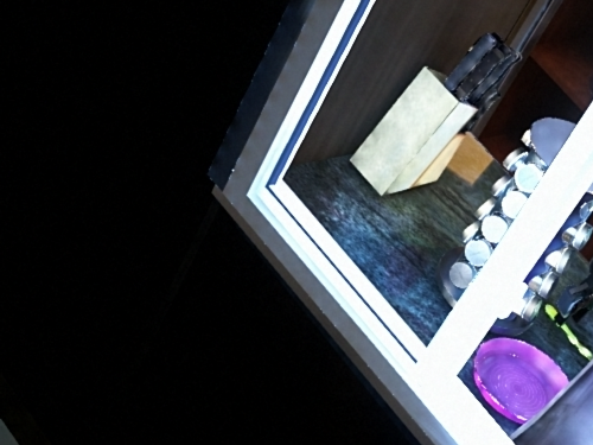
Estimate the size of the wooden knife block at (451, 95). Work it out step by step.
True size ≈ 34.5 cm
Endpoints: (377, 189), (500, 35)
Size in pixels = √((500 − 377)² + (189 − 35)²) = 197 px
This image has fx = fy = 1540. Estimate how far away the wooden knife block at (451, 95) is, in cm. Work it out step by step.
Distance from the camera = focal length × true size ÷ size in pixels = 1540 × 34.5 ÷ 197 = 269.7 cm
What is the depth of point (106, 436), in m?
3.030
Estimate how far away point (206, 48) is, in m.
2.616
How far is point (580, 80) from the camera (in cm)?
433.9
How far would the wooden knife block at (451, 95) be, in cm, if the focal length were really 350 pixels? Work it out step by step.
Distance from the camera = focal length × true size ÷ size in pixels = 350 × 34.5 ÷ 197 = 61.3 cm
